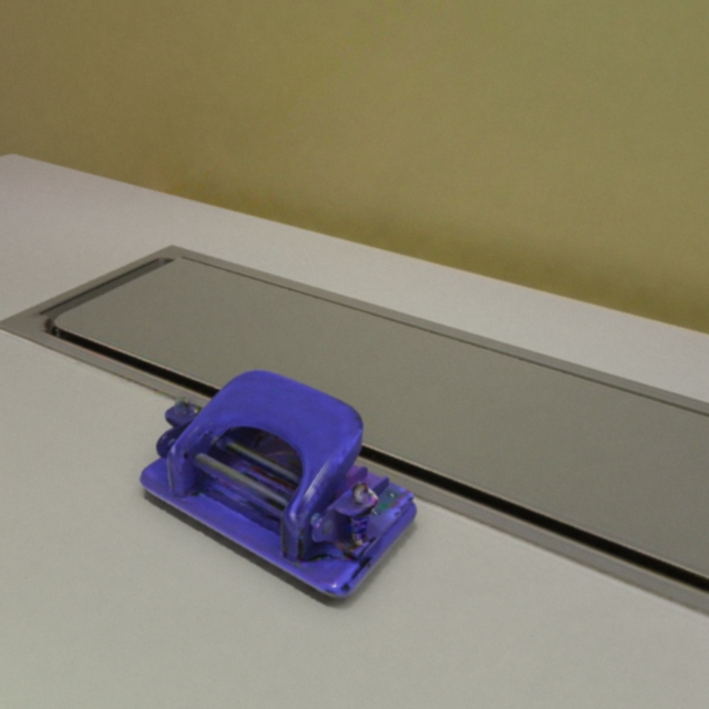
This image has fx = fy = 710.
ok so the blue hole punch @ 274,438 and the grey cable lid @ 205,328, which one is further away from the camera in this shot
The grey cable lid

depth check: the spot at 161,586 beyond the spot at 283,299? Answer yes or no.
No

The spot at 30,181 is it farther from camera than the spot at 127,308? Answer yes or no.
Yes

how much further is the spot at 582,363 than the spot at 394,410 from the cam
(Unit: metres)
0.051 metres

